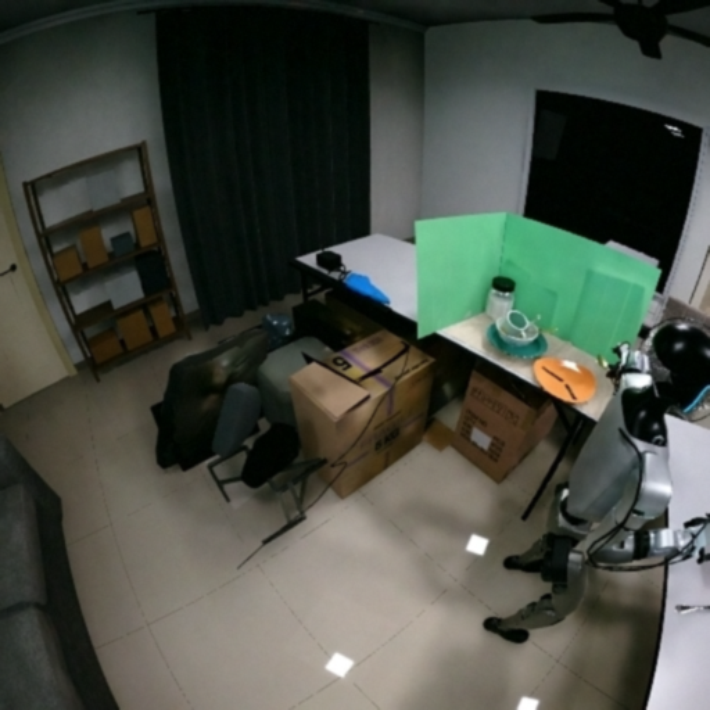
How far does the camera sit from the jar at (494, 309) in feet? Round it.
~5 feet

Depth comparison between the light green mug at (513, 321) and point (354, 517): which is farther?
Point (354, 517)

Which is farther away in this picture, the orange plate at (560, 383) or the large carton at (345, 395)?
The large carton

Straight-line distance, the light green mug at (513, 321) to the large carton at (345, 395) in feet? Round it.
~2 feet

